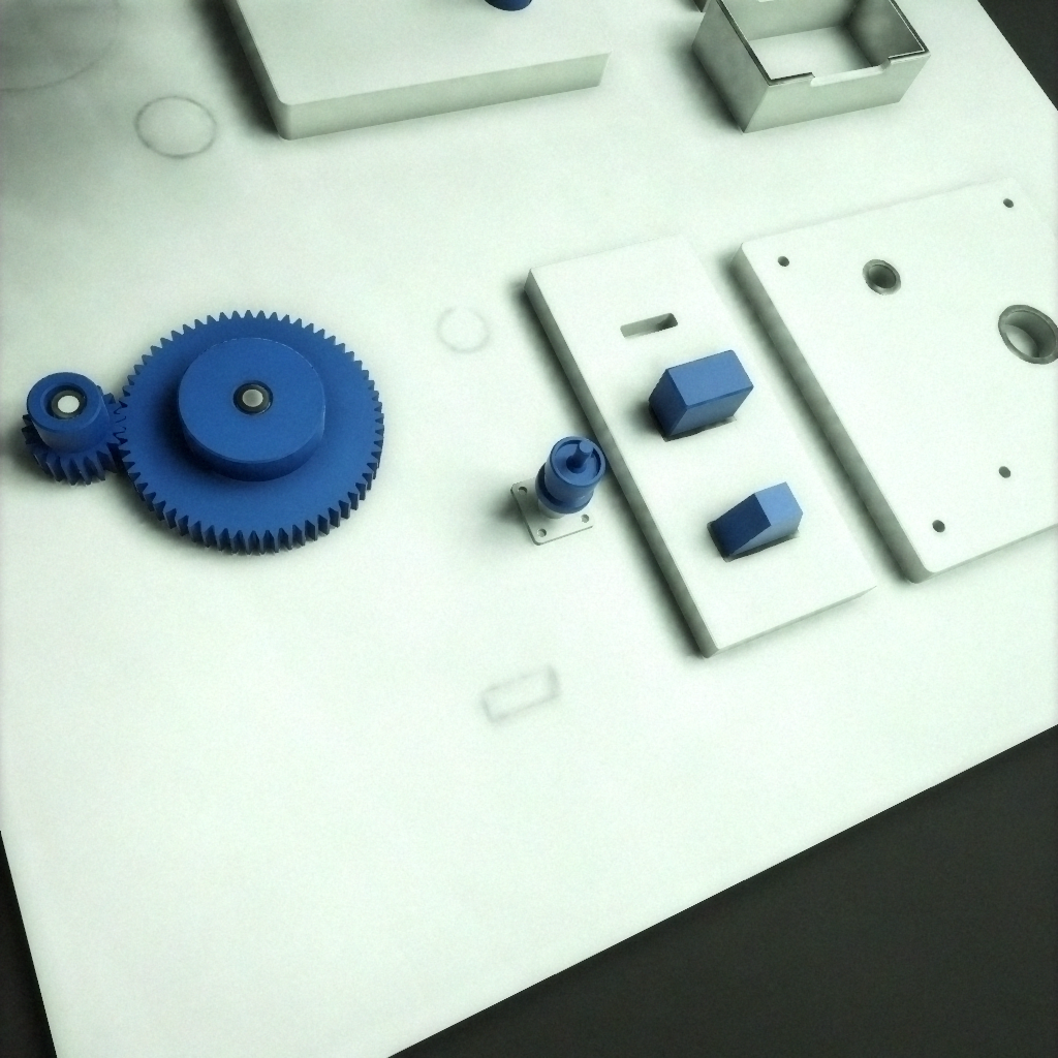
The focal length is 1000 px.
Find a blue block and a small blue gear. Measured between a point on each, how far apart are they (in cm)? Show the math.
Blue block: pixel (761, 515), depth ≈ 24.2 cm
Small blue gear: pixel (75, 442), depth ≈ 22.4 cm
Offset across the image ≈ 15.9 cm
Depth offset = 24.2 − 22.4 = 1.8 cm
Total distance = √(offset across the image² + depth offset²) = √(15.9² + 1.8²) = 16.0 cm
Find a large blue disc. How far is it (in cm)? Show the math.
Position in the image: (258, 500)
Opposite edges: (125, 432), (384, 432)
Apparent size = 384 − 125 = 259 px
Real size ≈ 6.0 cm
Distance from the camera = focal length × real size ÷ apparent size = 1000 × 6.0 ÷ 259 = 23.2 cm
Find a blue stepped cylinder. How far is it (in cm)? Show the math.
Position in the image: (568, 459)
Opposite edges: (545, 462), (595, 487)
Apparent size = √((595 − 545)² + (487 − 462)²) = 56 px
Real size ≈ 1.3 cm
Distance from the camera = focal length × real size ÷ apparent size = 1000 × 1.3 ÷ 56 = 23.2 cm
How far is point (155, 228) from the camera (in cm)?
26.7
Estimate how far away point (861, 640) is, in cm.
26.1
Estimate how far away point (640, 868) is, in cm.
22.7
